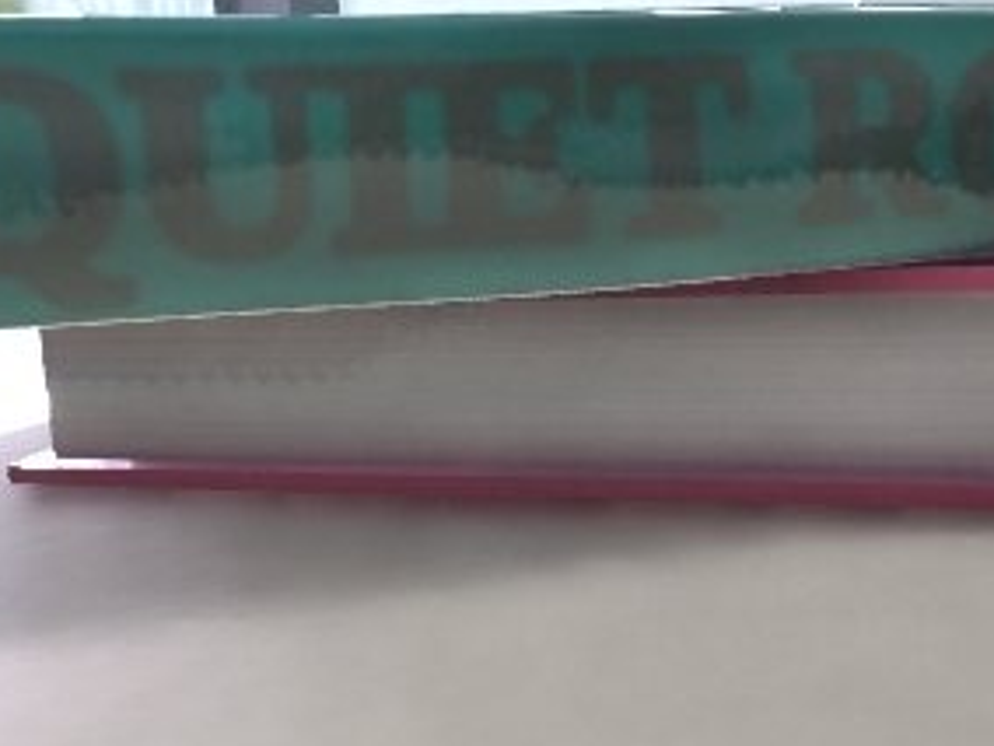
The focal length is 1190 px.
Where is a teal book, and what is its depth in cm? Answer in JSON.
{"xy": [19, 197], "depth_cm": 11.0}
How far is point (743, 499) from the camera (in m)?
0.150
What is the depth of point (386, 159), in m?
0.118
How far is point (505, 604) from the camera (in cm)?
12.0
